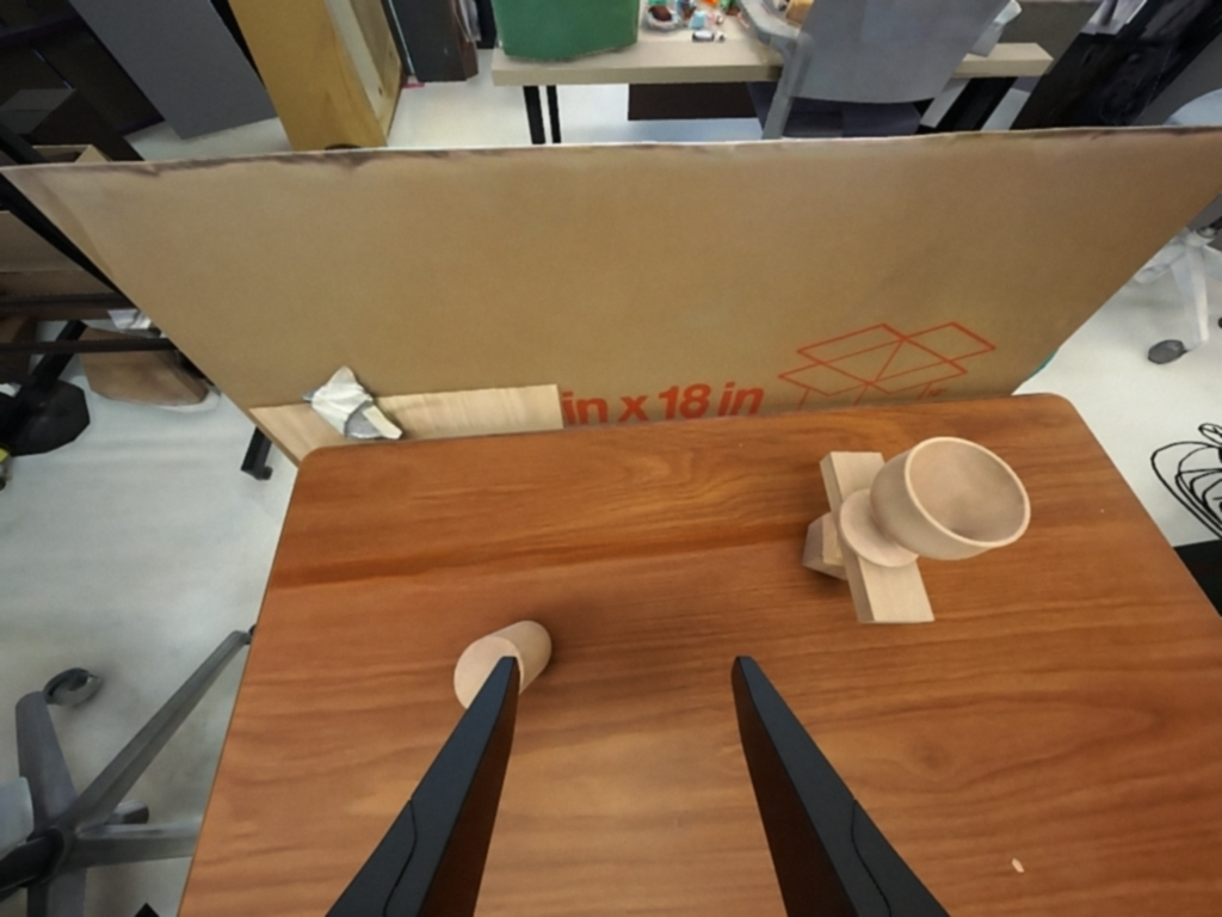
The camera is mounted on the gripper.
From the camera's viewpoint, the farther of the office chair located at 80,845 and the wooden cup located at 944,475 is the office chair.
From the look of it, the cardboard backdrop located at 748,252 is 22.6 cm from the camera.
In reality, the wooden cup located at 944,475 is 4.6 cm wide.
